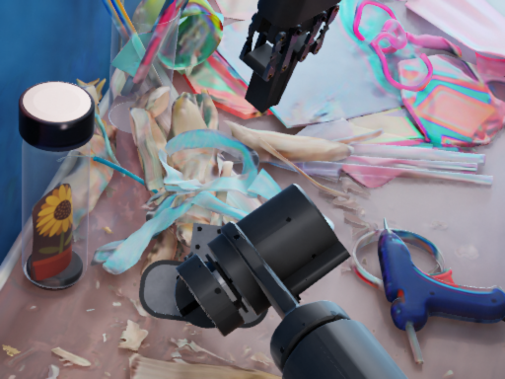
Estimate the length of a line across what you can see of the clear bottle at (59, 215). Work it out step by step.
Actual size ≈ 6.0 cm
Edges: (21, 214), (88, 216)
Size in the image = √((88 - 21)² + (216 - 214)²) = 67 px
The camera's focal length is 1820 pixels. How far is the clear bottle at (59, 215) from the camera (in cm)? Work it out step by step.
Depth = focal length · actual size / size in the image = 1820 · 6.0 / 67 = 163.0 cm
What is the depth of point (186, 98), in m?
1.874
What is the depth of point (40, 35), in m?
1.673
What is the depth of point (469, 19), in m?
2.108
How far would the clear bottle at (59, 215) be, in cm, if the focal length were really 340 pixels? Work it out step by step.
Depth = focal length · actual size / size in the image = 340 · 6.0 / 67 = 30.4 cm
